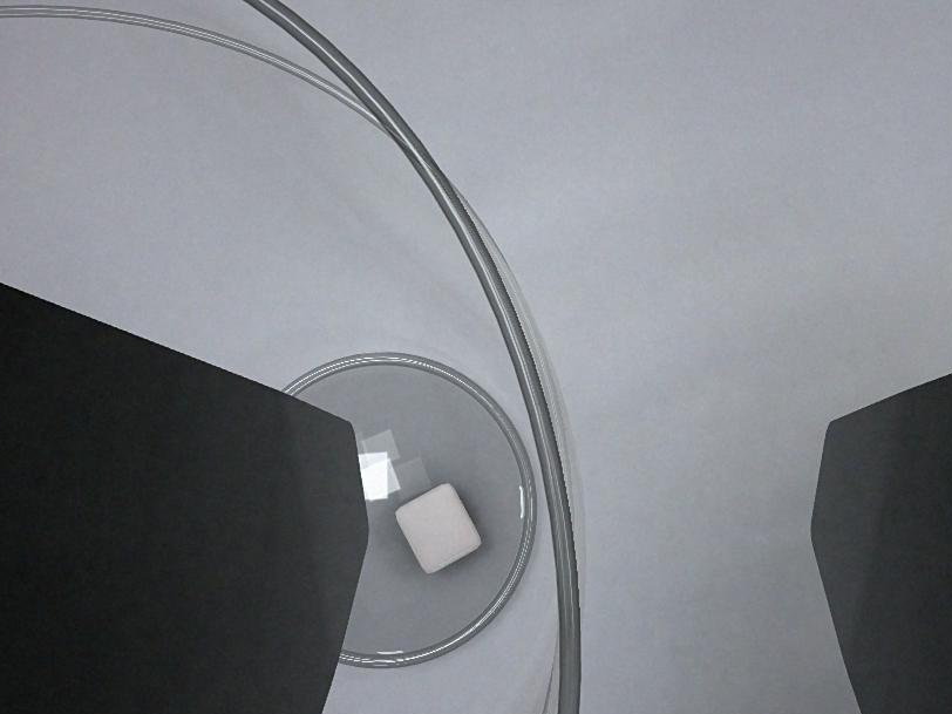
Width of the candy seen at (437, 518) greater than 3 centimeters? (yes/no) No.
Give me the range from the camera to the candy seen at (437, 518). Somewhere near 20.2 centimeters.
